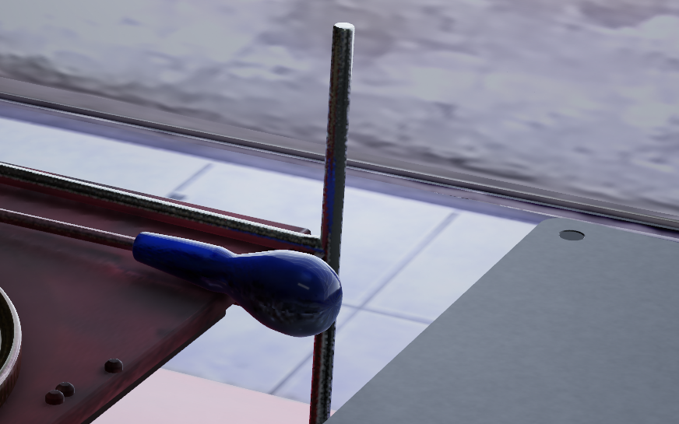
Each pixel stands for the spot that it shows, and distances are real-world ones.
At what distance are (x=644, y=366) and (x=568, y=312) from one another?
6.0cm

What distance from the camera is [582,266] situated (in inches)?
53.50

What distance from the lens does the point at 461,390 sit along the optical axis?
1.232 meters

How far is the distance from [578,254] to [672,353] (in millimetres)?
110

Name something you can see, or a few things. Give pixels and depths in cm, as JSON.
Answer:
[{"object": "blue handled screwdriver", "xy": [273, 296], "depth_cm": 119.4}]

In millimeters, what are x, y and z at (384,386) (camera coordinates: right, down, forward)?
(19, 73, 1232)

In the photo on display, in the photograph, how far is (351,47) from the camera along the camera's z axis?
1.223 metres

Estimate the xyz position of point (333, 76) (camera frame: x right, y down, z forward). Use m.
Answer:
(-0.002, -0.056, 1.228)

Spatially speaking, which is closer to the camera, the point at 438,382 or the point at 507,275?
the point at 438,382

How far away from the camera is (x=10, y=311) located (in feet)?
3.841

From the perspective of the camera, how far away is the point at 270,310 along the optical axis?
119.6 centimetres

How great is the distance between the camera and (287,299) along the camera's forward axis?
3.907 feet

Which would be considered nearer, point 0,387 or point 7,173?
point 0,387

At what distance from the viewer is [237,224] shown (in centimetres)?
127.4

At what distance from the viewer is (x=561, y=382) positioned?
124.4 centimetres

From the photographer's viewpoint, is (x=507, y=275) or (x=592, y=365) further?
(x=507, y=275)

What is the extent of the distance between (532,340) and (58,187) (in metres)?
0.220

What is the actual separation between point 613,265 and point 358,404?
0.646 feet
